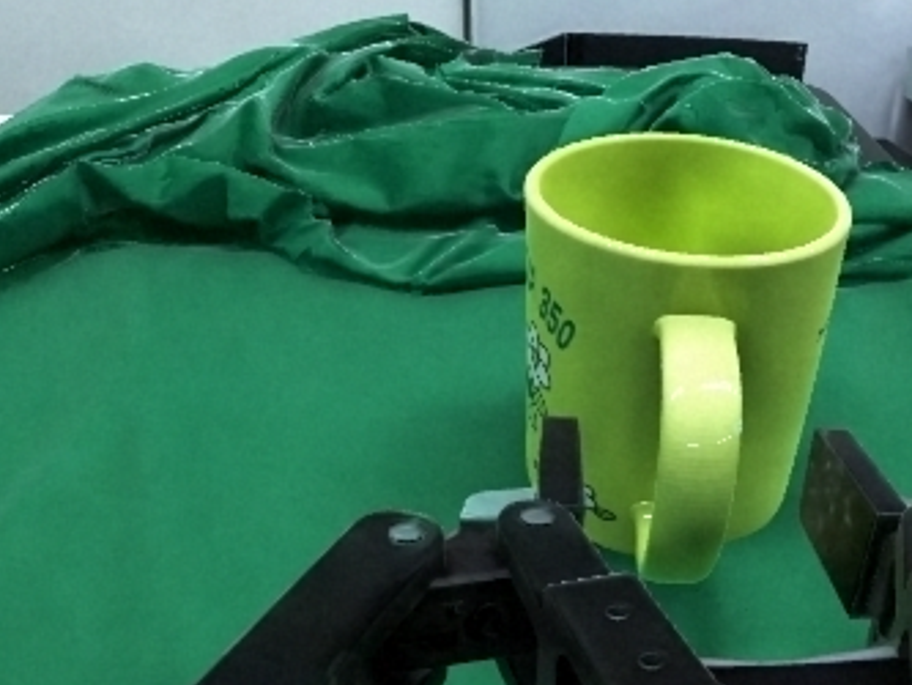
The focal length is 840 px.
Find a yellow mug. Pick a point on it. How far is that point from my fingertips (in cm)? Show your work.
Where the fingertips would meet: pixel (689, 461), depth ~ 16.7 cm
Yellow mug: pixel (639, 332), depth ~ 19.2 cm
Forward = object depth - fingertip depth = 19.2 - 16.7 = 2.5 cm
Right of the fingertips ~ -0.7 cm
Down from the fingertips ~ -2.5 cm
Straight-line distance = sqrt(forward**2 + right**2 + down**2) = sqrt(2.5**2 + (-0.7)**2 + (-2.5)**2) = 3.6 cm
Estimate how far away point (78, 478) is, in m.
0.24
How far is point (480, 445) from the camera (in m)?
0.27
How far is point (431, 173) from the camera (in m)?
0.40
